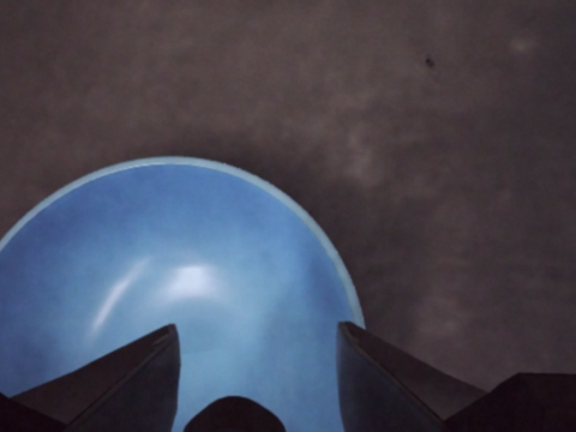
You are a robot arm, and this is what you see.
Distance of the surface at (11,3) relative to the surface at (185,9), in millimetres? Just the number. 97
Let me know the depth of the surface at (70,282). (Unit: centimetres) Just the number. 22.2
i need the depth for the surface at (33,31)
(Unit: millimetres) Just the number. 297
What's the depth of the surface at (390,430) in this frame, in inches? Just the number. 3.5
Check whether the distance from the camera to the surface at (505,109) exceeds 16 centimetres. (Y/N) Y.
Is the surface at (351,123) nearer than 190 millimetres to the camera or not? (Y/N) N.
